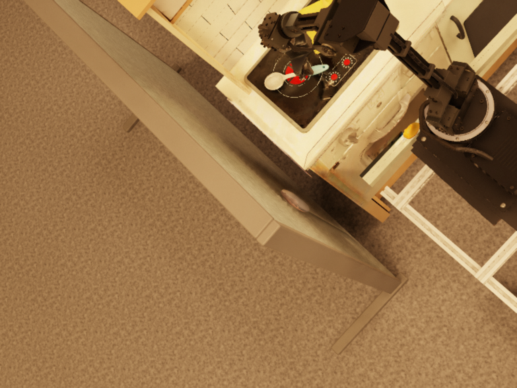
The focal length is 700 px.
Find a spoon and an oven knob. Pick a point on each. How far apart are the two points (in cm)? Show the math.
Spoon: pixel (272, 78), depth: about 141.8 cm
Oven knob: pixel (349, 137), depth: about 139.1 cm
Difference in the image plane: about 19.5 cm
Depth difference = 141.8 - 139.1 = 2.7 cm
Distance = sqrt(difference in the image plane^2 + depth difference^2) = sqrt(19.5^2 + 2.7^2) = 19.7 cm
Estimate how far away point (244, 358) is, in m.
2.008
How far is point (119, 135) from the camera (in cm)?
236.4
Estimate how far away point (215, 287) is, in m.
2.094
